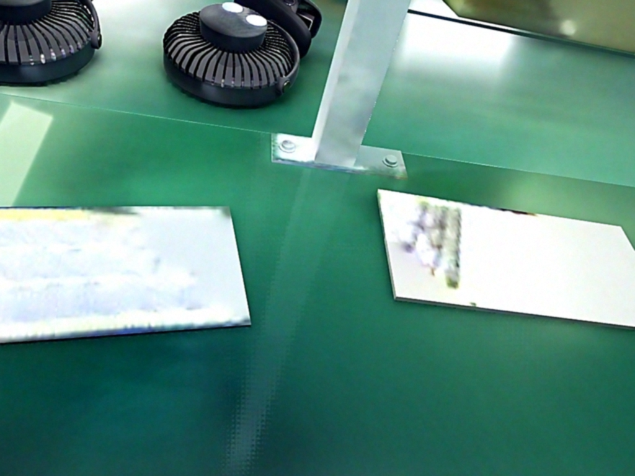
Find the real distance, not the image one, between the spot at pixel x=242, y=261 and the spot at pixel x=164, y=432.
15.3 cm
Estimate how far the black fan at pixel x=244, y=37 lies from the grey metal post at pixel x=362, y=46 in the physical scene.
17.0 cm
the grey metal post at pixel x=362, y=46 further than 29 cm from cam
Reply YES or NO.
YES
